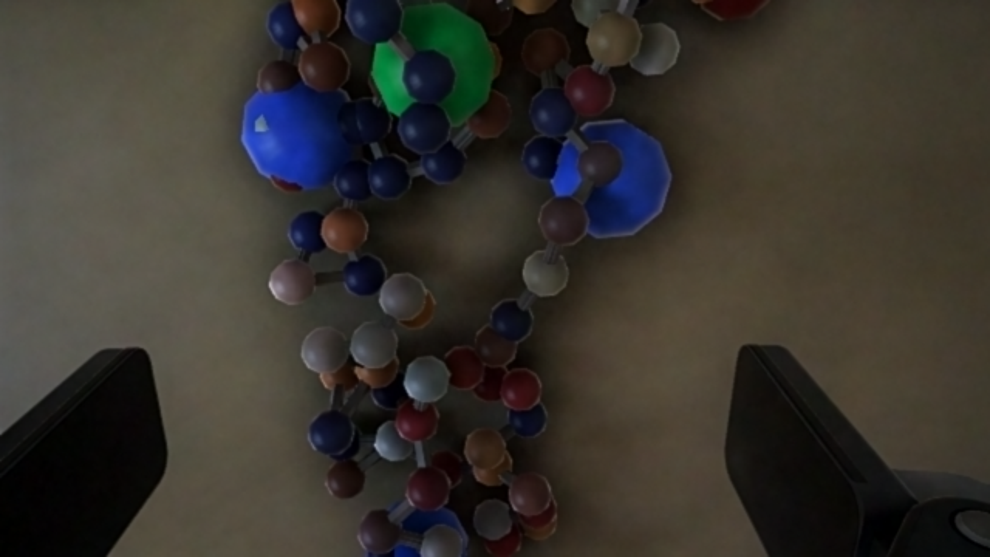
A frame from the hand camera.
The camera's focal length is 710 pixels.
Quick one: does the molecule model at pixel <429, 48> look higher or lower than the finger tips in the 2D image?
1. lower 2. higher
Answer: 2. higher
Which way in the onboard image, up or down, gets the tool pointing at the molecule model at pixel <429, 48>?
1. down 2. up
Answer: 2. up
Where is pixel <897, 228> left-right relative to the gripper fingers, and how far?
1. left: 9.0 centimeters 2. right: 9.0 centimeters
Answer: 2. right: 9.0 centimeters
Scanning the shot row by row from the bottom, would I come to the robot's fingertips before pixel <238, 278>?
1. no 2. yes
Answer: 2. yes
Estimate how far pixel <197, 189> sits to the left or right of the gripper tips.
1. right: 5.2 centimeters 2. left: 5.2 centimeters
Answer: 2. left: 5.2 centimeters
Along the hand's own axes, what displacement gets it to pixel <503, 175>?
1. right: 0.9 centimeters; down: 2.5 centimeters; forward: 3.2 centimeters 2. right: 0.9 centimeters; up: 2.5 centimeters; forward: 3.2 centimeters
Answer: 2. right: 0.9 centimeters; up: 2.5 centimeters; forward: 3.2 centimeters
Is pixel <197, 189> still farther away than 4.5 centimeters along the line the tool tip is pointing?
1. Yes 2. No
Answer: 2. No
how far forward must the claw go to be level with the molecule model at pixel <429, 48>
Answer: 1.0 centimeters
